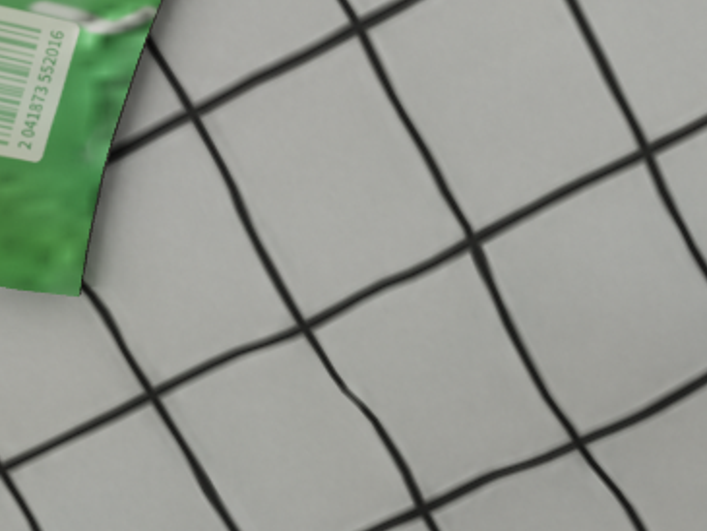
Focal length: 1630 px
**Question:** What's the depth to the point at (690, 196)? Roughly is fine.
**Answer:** 31 centimeters

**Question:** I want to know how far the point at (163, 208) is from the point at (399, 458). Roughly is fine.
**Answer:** 7 centimeters

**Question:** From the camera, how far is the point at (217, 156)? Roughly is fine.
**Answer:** 33 centimeters

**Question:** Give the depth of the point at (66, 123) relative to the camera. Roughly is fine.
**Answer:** 32 centimeters

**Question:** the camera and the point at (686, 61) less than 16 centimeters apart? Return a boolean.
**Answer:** False

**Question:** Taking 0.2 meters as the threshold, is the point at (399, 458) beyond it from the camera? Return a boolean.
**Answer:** True

